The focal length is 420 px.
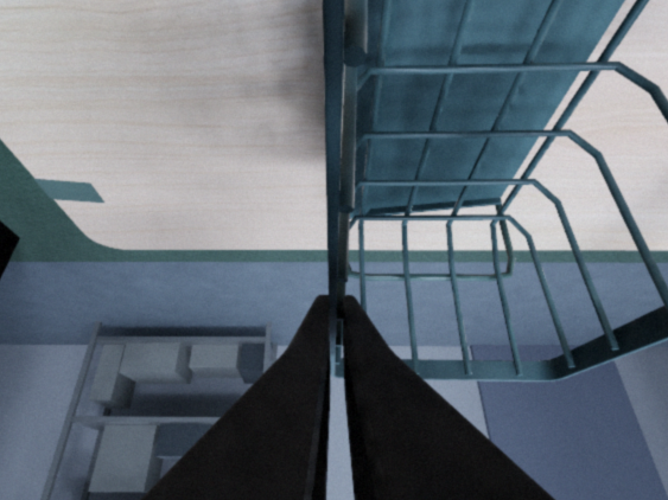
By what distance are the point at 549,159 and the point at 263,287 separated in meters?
1.855

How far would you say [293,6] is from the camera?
0.160m

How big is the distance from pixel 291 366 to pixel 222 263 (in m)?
1.796

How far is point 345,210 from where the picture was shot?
62 millimetres

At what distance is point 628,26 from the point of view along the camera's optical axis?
10.6 centimetres

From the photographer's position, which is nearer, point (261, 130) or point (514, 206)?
point (261, 130)

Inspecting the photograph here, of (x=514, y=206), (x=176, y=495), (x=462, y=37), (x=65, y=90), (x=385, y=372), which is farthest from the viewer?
(x=514, y=206)

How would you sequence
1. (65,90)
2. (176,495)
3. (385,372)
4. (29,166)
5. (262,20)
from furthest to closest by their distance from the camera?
(29,166) → (65,90) → (262,20) → (385,372) → (176,495)

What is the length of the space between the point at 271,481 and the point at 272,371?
2.5 cm

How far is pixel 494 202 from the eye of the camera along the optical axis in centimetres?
21.3

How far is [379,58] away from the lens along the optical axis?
0.113m

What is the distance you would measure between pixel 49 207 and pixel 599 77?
5.463ft

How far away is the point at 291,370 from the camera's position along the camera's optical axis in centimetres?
7.5

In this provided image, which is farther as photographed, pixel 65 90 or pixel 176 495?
pixel 65 90

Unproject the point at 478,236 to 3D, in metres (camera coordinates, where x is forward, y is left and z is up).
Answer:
(0.321, -0.109, 0.012)

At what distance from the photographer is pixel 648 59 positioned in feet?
0.622

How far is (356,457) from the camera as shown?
96 millimetres

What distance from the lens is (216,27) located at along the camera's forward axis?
0.547 feet

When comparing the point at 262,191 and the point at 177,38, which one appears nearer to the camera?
the point at 177,38

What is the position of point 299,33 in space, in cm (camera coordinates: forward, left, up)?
(17.1, 1.5, 9.3)

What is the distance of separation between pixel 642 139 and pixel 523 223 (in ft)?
0.295

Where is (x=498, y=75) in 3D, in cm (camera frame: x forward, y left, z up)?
(14.1, -5.6, 6.0)

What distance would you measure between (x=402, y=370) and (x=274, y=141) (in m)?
0.178
